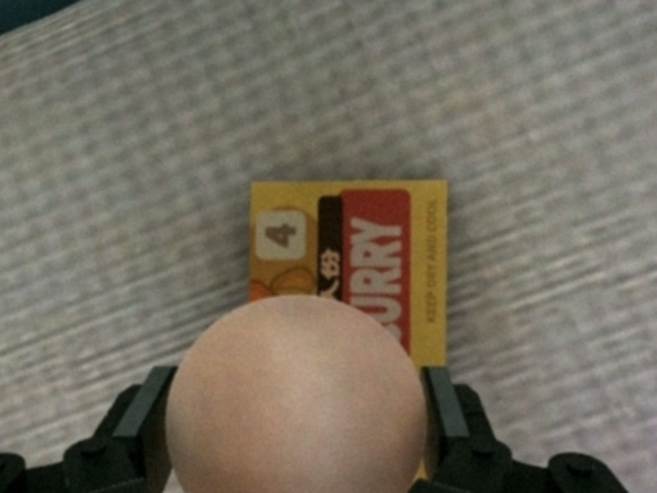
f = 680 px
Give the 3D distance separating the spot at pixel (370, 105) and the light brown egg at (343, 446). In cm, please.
15.2 centimeters

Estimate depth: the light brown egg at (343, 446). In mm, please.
141 millimeters

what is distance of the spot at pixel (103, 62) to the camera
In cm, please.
27.6 centimeters

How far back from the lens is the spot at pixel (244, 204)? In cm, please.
26.4 centimeters

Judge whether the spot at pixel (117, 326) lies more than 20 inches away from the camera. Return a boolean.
false

